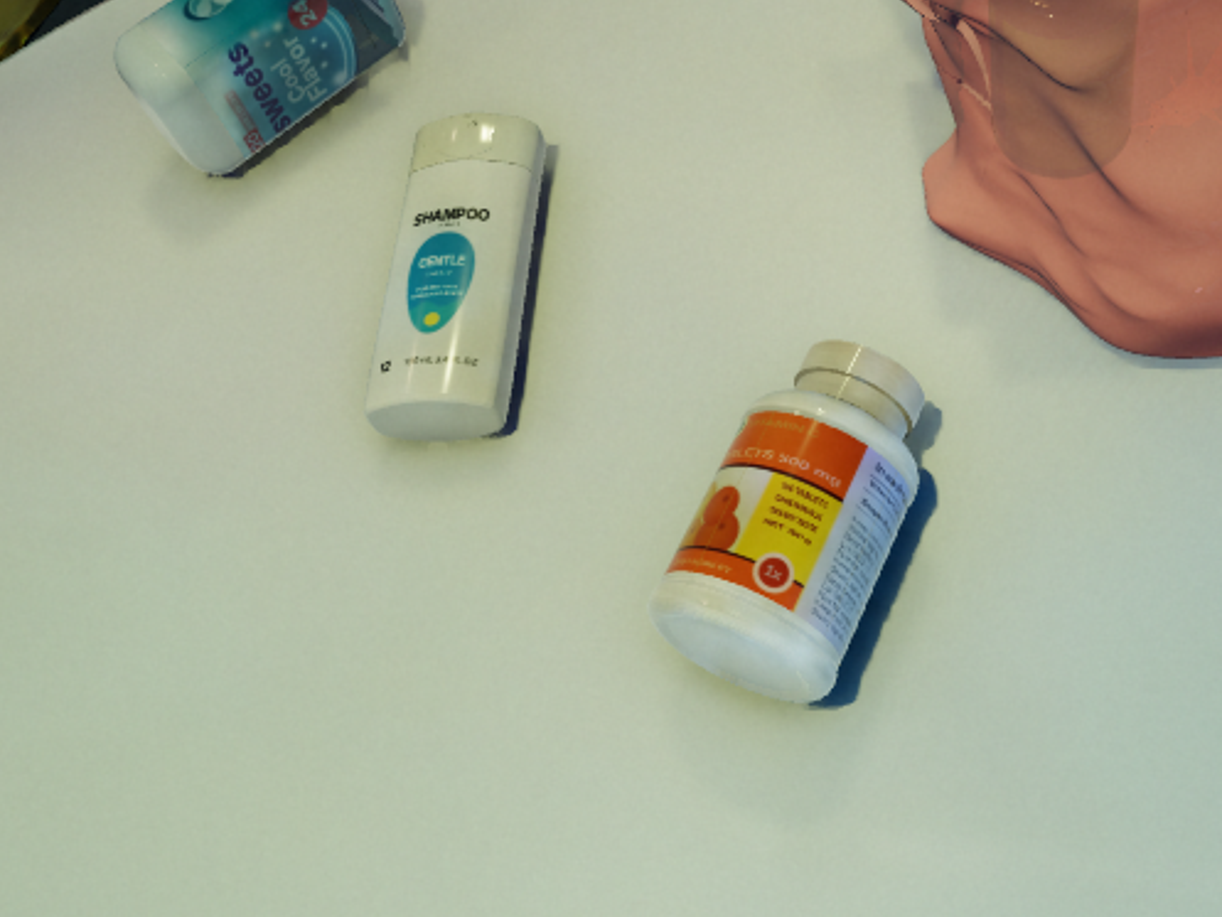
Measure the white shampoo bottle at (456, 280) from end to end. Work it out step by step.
Physical size ≈ 10.1 cm
Opposite edges: (430, 442), (477, 160)
Size in pixels = sqrt((477 - 430)^2 + (442 - 160)^2) = 286 px
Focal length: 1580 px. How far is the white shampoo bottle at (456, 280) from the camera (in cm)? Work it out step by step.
Distance from the camera = focal length * physical size / size in pixels = 1580 * 10.1 / 286 = 55.8 cm
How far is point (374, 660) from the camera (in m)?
0.481
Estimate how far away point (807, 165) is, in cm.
57.6
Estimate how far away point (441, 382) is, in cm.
50.3
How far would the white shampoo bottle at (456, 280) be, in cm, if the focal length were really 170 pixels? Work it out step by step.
Distance from the camera = focal length * physical size / size in pixels = 170 * 10.1 / 286 = 6.0 cm
